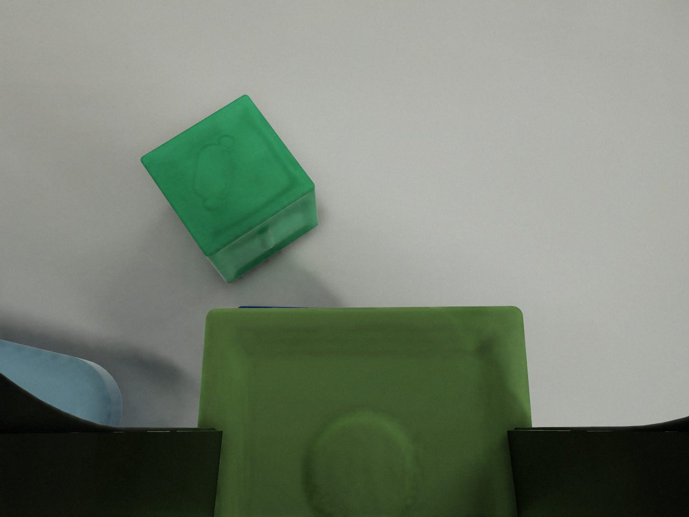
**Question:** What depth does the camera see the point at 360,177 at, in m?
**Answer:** 0.310m.

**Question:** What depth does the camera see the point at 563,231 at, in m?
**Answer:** 0.305m.

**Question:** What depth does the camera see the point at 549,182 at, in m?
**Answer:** 0.312m.

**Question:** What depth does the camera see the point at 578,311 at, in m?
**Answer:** 0.294m.

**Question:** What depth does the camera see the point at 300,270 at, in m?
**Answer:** 0.297m.

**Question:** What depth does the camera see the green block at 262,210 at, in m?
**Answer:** 0.249m.

